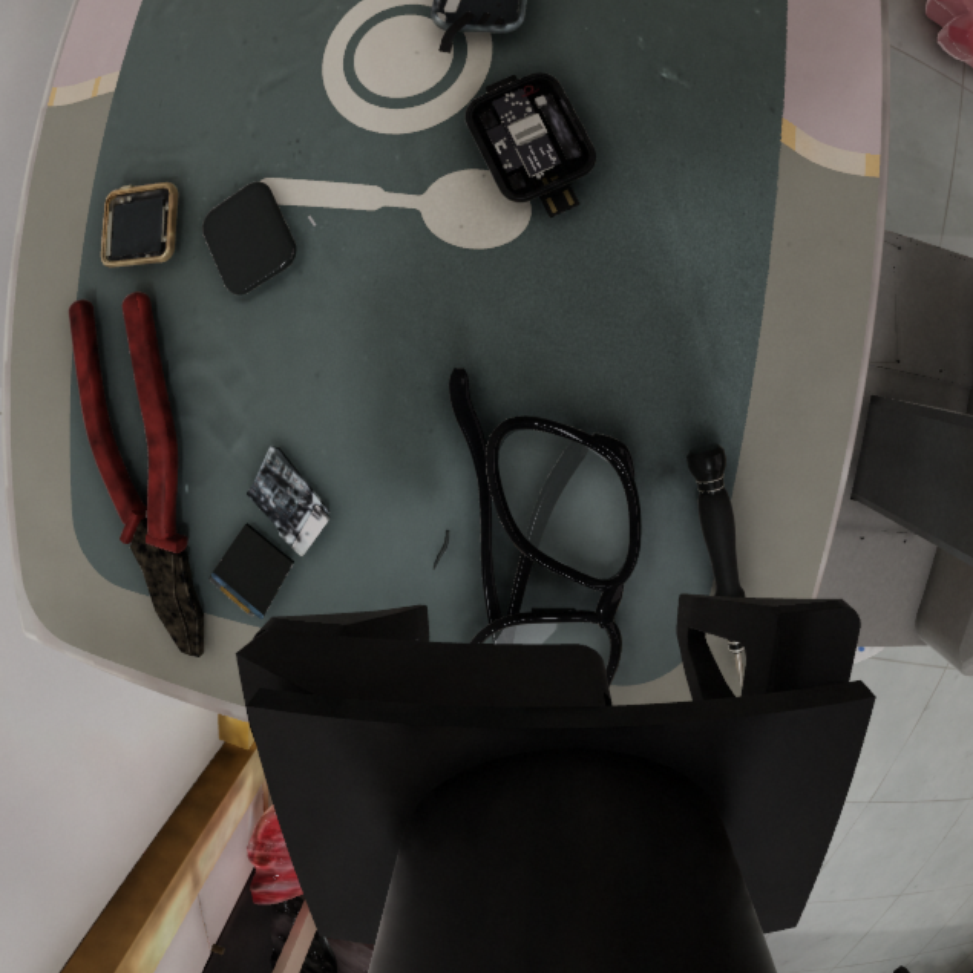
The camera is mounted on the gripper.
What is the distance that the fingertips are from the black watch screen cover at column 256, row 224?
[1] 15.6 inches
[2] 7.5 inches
[2] 7.5 inches
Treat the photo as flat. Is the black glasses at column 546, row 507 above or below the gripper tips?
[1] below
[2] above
[2] above
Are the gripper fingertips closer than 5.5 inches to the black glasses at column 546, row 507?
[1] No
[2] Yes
[2] Yes
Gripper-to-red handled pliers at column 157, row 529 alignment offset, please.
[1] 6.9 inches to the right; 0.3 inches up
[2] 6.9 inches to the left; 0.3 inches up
[2] 6.9 inches to the left; 0.3 inches up
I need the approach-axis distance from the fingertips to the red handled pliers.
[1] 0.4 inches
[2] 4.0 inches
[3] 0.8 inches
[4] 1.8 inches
[4] 1.8 inches
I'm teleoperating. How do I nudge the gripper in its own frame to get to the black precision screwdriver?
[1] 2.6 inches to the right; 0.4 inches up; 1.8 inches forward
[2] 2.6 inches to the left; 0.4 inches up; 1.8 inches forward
[1] 2.6 inches to the right; 0.4 inches up; 1.8 inches forward
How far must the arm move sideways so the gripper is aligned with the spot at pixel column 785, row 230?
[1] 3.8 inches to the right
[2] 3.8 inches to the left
[1] 3.8 inches to the right
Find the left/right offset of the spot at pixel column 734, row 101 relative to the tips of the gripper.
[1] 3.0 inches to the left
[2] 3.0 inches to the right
[2] 3.0 inches to the right
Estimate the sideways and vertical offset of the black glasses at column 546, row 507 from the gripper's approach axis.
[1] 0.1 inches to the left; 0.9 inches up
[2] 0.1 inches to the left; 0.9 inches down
[1] 0.1 inches to the left; 0.9 inches up
